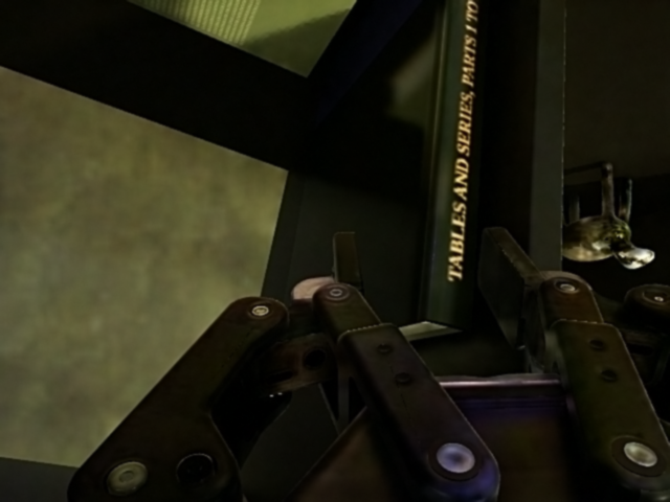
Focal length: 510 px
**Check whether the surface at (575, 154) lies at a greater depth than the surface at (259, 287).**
No.

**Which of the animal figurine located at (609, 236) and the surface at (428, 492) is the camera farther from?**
It would be the animal figurine located at (609, 236).

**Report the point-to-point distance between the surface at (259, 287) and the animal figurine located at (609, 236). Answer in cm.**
Best guess: 34.6 centimetres.

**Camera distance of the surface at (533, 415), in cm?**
The depth is 8.8 centimetres.

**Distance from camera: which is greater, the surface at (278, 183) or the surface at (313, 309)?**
The more distant is the surface at (278, 183).

